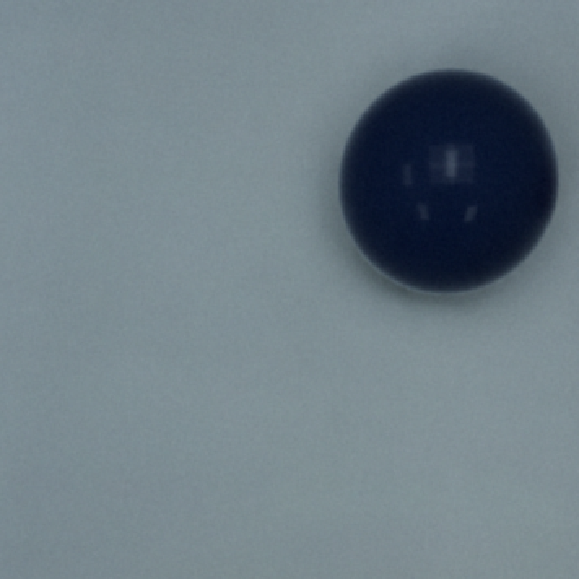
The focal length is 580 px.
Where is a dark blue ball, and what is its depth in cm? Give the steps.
Position in the image: (451, 168)
Opposite edges: (448, 68), (448, 294)
Apparent span = 294 - 68 = 226 px
Real span ~ 3.1 cm
Distance from the camera = focal length * real span / apparent span = 580 * 3.1 / 226 = 8.0 cm
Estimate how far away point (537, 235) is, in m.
0.083
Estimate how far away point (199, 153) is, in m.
0.111
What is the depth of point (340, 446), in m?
0.107
